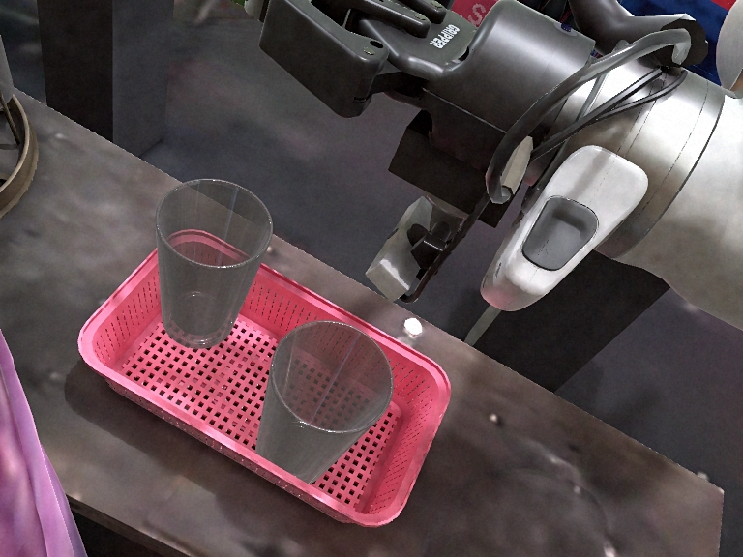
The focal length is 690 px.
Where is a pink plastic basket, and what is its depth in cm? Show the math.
Position in the image: (394, 470)
Edges: (222, 453), (314, 292)
Apparent size = √((314 - 222)² + (453 - 292)²) = 185 px
Actual size ≈ 13.4 cm
Depth = focal length · actual size / apparent size = 690 · 13.4 / 185 = 50.0 cm
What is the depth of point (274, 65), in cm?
149.7
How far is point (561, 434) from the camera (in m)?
0.574
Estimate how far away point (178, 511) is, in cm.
45.2
